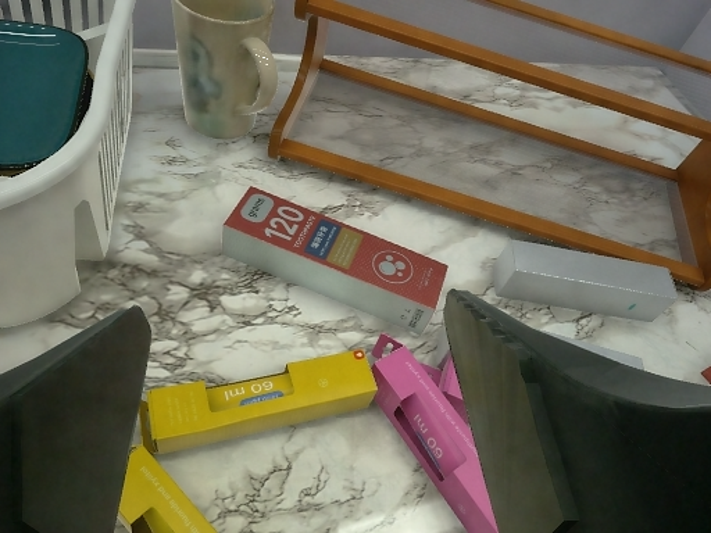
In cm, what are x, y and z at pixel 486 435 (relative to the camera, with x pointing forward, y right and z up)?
(12.3, 2.9, -3.8)

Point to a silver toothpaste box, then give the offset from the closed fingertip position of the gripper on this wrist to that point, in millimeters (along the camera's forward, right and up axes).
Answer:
(583, 279), offset (374, 230, -5)

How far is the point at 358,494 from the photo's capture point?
0.397 m

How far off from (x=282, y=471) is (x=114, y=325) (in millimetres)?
300

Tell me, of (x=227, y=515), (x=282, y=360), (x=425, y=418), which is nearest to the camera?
(x=227, y=515)

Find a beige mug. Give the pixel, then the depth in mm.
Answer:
[238, 54], 509 mm

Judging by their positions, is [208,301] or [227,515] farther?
[208,301]

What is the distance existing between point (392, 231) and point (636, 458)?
500 millimetres

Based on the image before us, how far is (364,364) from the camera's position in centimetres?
42.4

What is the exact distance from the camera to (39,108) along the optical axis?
46.2cm

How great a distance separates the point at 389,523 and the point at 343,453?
0.059 meters

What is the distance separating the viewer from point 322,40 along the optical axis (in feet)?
2.105

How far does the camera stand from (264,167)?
0.581m

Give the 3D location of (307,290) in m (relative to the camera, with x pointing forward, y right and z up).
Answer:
(0.497, -0.043, -0.022)

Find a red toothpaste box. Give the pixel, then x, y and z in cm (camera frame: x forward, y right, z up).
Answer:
(408, 282), at (47.3, 4.6, -1.4)

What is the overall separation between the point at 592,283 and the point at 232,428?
0.350m

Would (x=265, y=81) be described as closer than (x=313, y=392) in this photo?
No

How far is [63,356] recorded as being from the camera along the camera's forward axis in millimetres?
108

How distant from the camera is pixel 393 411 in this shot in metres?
0.425

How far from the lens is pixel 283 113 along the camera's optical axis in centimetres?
57.3
